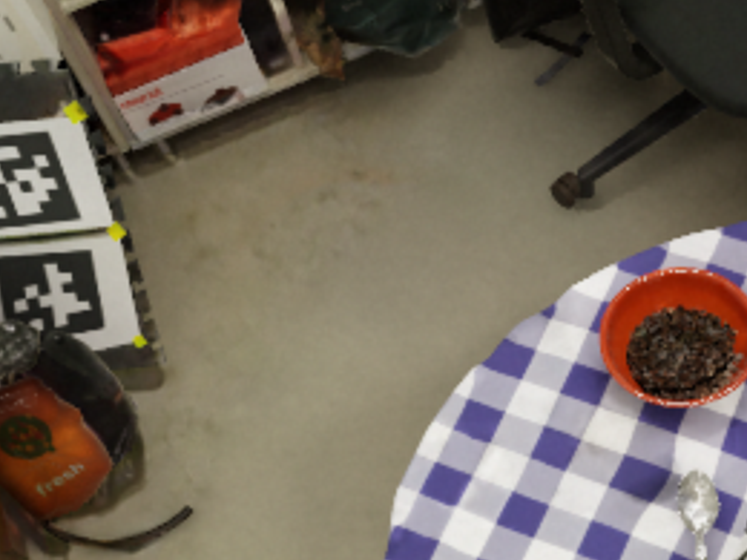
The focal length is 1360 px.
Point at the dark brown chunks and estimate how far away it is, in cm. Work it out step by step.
Position in the image: (699, 328)
Opposite edges: (626, 364), (734, 342)
Span in pixels = √((734 - 626)² + (364 - 342)²) = 110 px
Real span ≈ 11.4 cm
Distance = focal length × real span / span in pixels = 1360 × 11.4 / 110 = 140.9 cm
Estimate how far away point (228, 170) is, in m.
2.631
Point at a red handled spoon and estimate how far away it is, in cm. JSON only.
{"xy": [696, 483], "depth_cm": 137.9}
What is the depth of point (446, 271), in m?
2.430
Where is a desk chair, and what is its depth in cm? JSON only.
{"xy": [745, 41], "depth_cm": 194.3}
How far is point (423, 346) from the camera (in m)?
2.374
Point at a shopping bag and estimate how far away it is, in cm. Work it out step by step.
Position in the image: (47, 432)
Opposite edges: (1, 488), (123, 390)
Span in pixels = √((123 - 1)² + (488 - 390)²) = 156 px
Real span ≈ 25.5 cm
Distance = focal length × real span / span in pixels = 1360 × 25.5 / 156 = 222.3 cm
